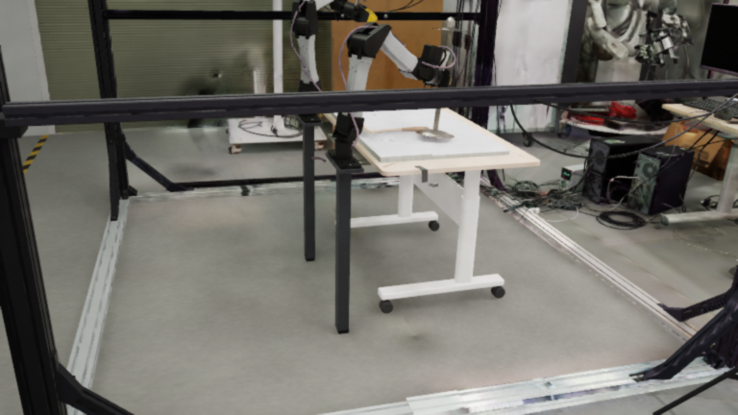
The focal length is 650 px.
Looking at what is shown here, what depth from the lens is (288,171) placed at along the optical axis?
4130 mm

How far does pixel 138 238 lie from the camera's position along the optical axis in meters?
3.123

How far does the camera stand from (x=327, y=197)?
3706mm

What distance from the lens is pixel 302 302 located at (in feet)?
8.493

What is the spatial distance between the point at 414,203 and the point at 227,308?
1.446m

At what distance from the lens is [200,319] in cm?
245.2

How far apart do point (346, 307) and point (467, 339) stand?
1.501ft

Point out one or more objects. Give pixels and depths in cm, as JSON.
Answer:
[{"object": "silver metal utensil stand", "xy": [441, 134], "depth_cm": 245.5}]

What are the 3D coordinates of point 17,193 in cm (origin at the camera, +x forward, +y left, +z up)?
(139.3, 75.7, 3.0)

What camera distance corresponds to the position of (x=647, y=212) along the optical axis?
3.528m

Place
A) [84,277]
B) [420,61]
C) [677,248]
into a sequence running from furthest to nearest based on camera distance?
[677,248], [84,277], [420,61]

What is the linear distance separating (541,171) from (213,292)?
8.034ft

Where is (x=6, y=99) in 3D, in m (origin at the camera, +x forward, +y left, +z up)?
(1.361, 0.764, 0.228)

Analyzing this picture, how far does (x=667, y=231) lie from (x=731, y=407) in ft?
4.776

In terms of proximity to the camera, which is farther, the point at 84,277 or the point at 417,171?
the point at 84,277

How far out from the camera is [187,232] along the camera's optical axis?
319.9 centimetres

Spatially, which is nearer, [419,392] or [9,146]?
[9,146]

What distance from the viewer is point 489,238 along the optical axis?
126.37 inches
